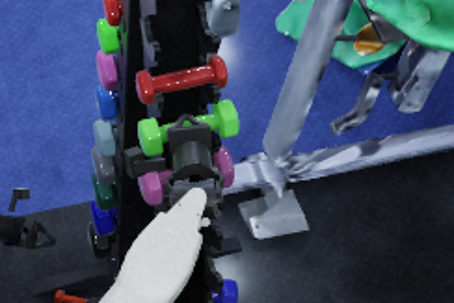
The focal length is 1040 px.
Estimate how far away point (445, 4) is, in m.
2.018
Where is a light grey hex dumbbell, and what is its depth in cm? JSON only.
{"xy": [101, 129], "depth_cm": 208.9}
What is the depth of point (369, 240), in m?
2.718
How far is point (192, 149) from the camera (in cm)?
157.4
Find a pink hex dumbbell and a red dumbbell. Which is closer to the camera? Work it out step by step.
Pink hex dumbbell: at (108, 77), depth ~ 189.0 cm
Red dumbbell: at (142, 88), depth ~ 161.5 cm
Compare the depths: 161.5 < 189.0
Closer: red dumbbell
